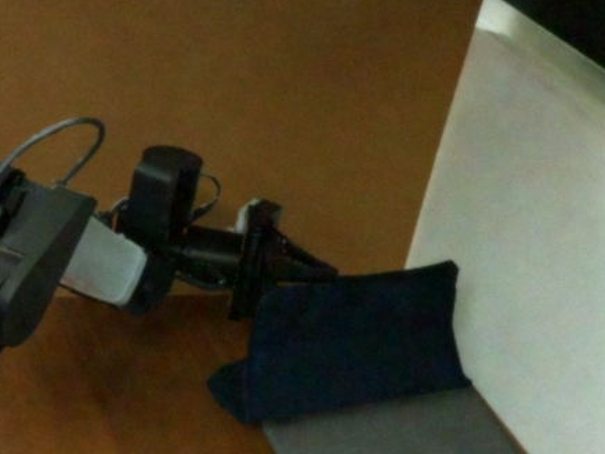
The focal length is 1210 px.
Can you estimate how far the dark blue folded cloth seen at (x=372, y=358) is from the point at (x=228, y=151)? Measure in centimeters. 28 centimetres.
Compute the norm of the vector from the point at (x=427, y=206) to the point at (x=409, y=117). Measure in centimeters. 12 centimetres.
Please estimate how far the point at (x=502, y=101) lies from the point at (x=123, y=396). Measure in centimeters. 51 centimetres.
